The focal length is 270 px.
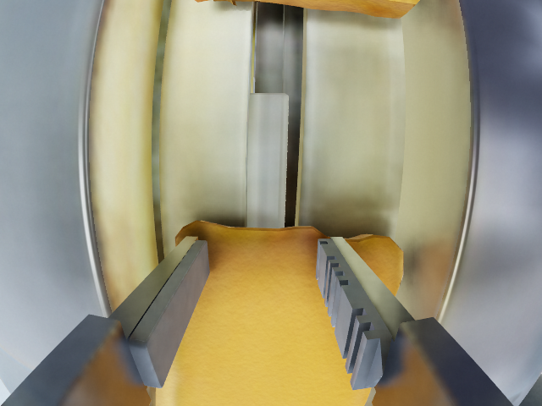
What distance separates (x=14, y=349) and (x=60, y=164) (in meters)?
0.098

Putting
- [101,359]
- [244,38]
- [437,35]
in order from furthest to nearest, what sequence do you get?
[244,38] > [437,35] > [101,359]

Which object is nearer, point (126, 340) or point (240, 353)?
point (126, 340)

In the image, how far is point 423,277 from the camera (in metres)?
0.070

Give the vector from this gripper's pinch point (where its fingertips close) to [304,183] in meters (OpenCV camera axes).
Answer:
(0.013, -0.022, 0.013)

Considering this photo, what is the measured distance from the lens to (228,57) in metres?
0.080

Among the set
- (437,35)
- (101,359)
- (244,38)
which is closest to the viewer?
(101,359)

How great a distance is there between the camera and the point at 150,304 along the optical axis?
0.041 meters

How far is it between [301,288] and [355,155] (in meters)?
0.047

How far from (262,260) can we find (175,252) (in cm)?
2.6

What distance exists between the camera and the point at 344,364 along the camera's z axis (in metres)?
0.074

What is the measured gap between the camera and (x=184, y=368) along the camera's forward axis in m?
0.073

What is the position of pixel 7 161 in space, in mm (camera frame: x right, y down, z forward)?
(-76, -12, 50)

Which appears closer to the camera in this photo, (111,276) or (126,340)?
(126,340)

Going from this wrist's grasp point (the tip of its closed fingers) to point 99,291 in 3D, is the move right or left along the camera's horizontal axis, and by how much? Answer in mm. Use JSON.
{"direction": "left", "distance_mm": 43}

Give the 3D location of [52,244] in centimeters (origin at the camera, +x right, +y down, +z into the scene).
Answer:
(-5.9, 1.1, 5.5)

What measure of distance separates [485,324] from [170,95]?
0.431 ft

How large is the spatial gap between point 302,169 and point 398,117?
0.039 m

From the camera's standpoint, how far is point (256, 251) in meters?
0.077

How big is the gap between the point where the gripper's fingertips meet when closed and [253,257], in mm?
3

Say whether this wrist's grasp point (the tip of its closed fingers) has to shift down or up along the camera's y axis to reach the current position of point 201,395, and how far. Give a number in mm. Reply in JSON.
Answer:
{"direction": "down", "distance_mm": 50}

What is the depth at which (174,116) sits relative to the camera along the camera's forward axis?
0.084m

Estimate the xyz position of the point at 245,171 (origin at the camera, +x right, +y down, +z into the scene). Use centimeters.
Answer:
(-0.9, -1.1, 8.8)

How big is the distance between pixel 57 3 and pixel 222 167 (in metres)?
0.075

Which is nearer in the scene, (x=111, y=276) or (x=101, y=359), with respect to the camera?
(x=101, y=359)

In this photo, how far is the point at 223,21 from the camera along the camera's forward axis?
77 millimetres

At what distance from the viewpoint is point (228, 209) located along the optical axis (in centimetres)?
9.0
